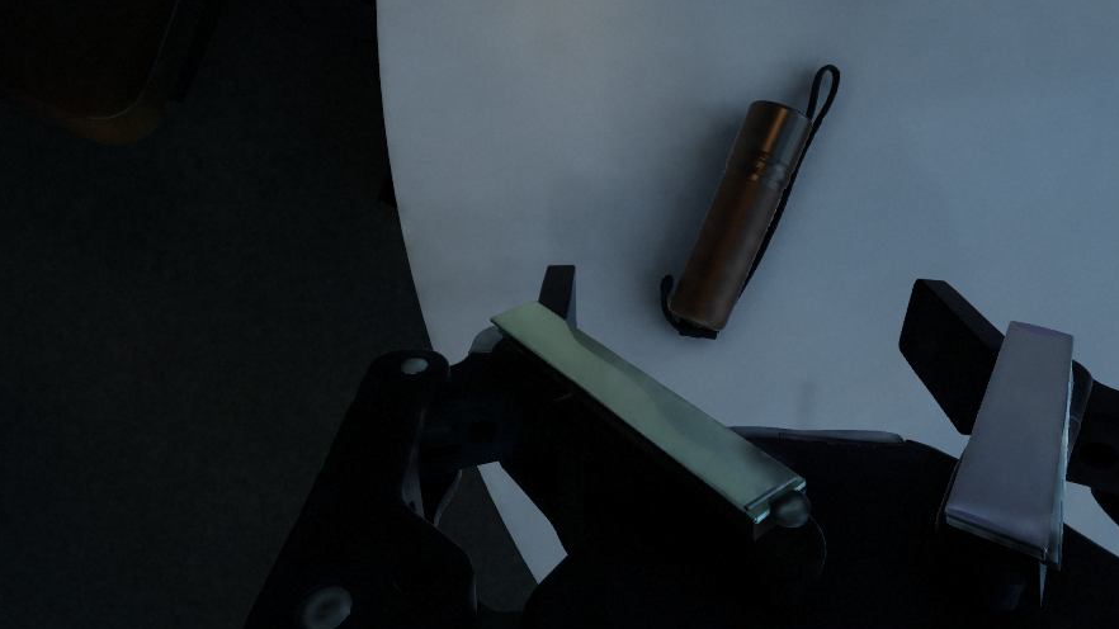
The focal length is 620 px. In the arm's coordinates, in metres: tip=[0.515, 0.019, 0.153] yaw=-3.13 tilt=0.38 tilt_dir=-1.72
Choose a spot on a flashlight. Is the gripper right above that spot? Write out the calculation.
Flashlight: pixel (759, 160)
Where the gripper would land: (688, 269)
Gap right in the picture ≈ 0.025 m
Gap up in the picture ≈ 0.044 m
Picture right, in the arm's axes = (cos(yaw), sin(yaw)) = (cos(-3.13), sin(-3.13)) = (-1.000, -0.012)
Picture up, in the arm's axes = (-sin(yaw), cos(yaw)) = (0.012, -1.000)
Move = gap right × picture right + gap up × picture up = 0.025 × (-1.000, -0.012) + 0.044 × (0.012, -1.000) = (-0.024, -0.044) m
Goal = tip + move = (0.515, 0.019) + (-0.024, -0.044) = (0.491, -0.025) m
Distance to move = √((-0.024)² + (-0.044)²) = 0.050 m
Lined up (within 0.02 m)? 0.050 ≥ 0.02, so no
